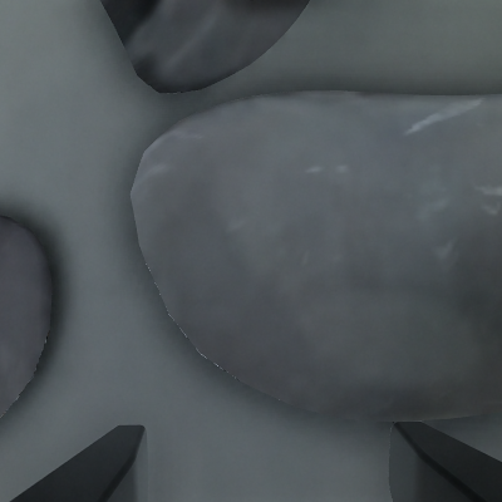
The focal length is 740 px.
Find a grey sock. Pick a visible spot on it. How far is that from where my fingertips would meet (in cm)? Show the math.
Where the fingertips would meet: at (267, 459), depth: about 10.7 cm
Grey sock: at (323, 281), depth: about 14.0 cm
Forward = object depth - fingertip depth = 14.0 - 10.7 = 3.3 cm
Right of the fingertips: about 1.3 cm
Down from the fingertips: about -2.4 cm
Distance = sqrt(forward^2 + right^2 + down^2) = sqrt(3.3^2 + 1.3^2 + (-2.4)^2) = 4.3 cm
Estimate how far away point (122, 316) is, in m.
0.144
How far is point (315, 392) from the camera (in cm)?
14.0
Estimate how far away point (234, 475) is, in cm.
14.4
